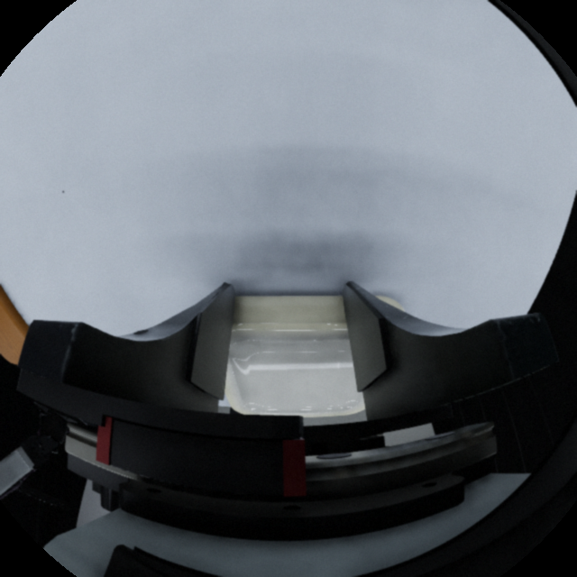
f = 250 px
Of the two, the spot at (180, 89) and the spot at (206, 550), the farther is the spot at (180, 89).
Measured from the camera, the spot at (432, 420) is 6.7 cm away.
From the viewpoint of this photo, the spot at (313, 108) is 9.2 cm away.
